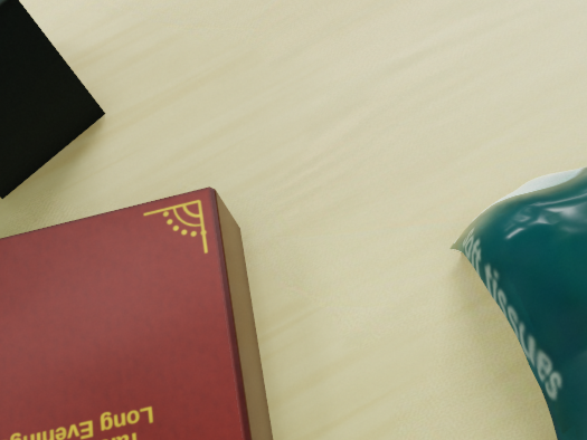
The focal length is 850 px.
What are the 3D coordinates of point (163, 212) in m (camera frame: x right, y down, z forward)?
(-0.070, -0.004, 0.466)

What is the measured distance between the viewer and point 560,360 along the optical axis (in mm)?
390

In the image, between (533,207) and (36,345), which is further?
(36,345)

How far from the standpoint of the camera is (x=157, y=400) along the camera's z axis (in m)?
0.422

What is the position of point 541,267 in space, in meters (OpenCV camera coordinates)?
(0.115, 0.022, 0.389)

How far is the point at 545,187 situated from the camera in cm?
41.7

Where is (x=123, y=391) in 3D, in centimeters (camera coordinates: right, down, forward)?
(-8.4, 8.5, 42.8)

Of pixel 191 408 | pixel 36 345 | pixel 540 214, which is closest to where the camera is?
pixel 540 214

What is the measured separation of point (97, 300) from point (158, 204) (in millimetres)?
61

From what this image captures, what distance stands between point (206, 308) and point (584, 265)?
0.614ft

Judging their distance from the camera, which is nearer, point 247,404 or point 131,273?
point 247,404

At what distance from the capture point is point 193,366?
1.397ft

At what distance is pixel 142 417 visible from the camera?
420 millimetres

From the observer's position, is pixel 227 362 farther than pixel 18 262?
No

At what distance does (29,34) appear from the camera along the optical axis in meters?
0.489

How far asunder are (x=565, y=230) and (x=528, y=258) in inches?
0.84

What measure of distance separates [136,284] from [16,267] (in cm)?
7.1

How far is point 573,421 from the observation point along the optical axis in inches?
15.21

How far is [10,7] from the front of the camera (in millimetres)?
468

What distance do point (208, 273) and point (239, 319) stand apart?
1.16 inches

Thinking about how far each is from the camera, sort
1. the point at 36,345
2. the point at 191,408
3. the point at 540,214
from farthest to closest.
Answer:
the point at 36,345, the point at 191,408, the point at 540,214

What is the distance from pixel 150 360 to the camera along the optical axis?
0.432m
